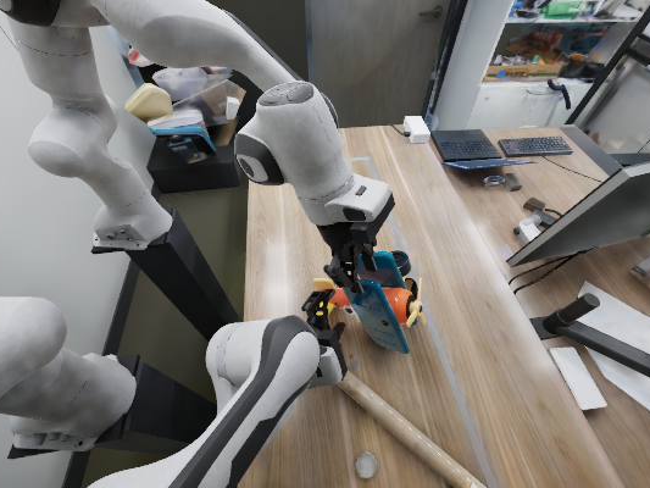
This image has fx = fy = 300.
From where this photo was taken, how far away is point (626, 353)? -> approximately 0.680 meters
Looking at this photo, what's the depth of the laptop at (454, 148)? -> approximately 1.247 meters
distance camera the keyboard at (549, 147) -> approximately 1.246 meters
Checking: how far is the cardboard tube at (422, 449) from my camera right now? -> approximately 0.574 meters
